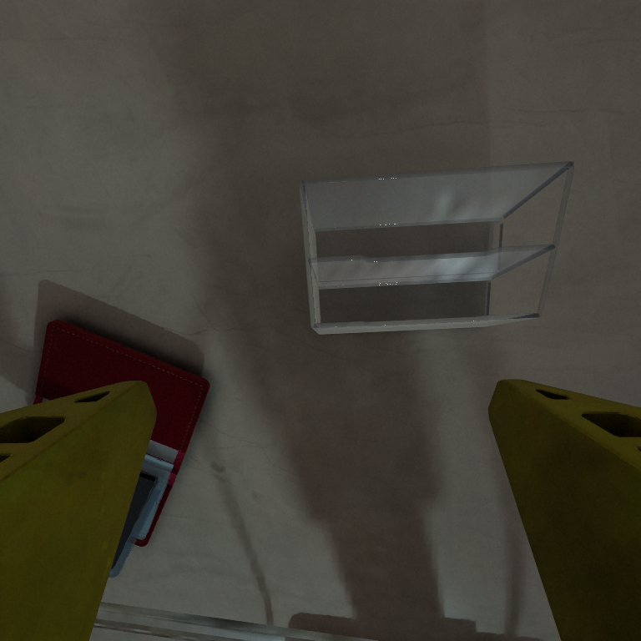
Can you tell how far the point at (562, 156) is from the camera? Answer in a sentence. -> The image puts the point at (562, 156) at a depth of 186 millimeters.
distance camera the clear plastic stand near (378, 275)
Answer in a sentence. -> The distance between the lens and the clear plastic stand near (378, 275) is 174 millimeters.
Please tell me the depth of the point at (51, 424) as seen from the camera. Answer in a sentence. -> The estimated depth of the point at (51, 424) from the camera is 71 millimeters.
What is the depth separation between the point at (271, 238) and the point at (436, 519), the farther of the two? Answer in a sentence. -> Measured from the camera, the point at (436, 519) sits behind the point at (271, 238) by 44 millimeters.
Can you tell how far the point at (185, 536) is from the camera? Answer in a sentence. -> The distance between the lens and the point at (185, 536) is 257 millimeters.
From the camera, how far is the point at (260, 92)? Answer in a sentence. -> The point at (260, 92) has a depth from the camera of 183 millimeters.
